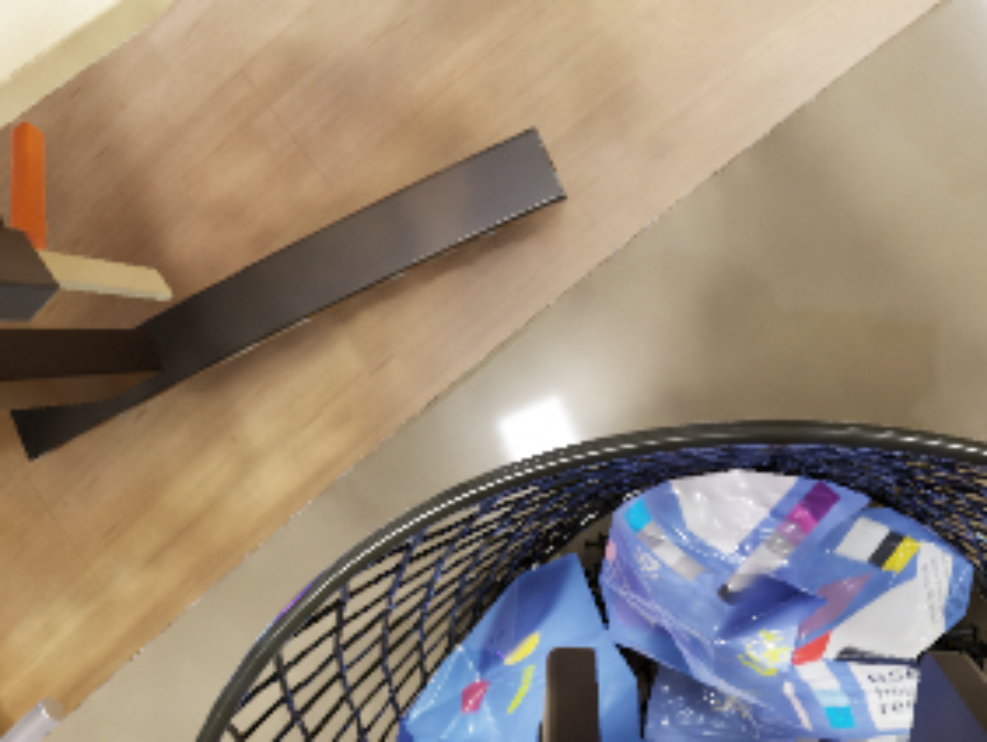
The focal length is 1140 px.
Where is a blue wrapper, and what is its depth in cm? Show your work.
Position in the image: (719, 572)
Edge pixels: (613, 522), (824, 605)
Span in the image = sqrt((824 - 613)**2 + (605 - 522)**2) = 227 px
True span ~ 4.1 cm
Depth = focal length * true span / span in the image = 1140 * 4.1 / 227 = 20.6 cm
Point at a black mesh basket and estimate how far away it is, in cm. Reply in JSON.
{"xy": [761, 435], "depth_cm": 13.6}
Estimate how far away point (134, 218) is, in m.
1.207
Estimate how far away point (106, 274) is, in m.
0.479
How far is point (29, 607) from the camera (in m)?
1.283
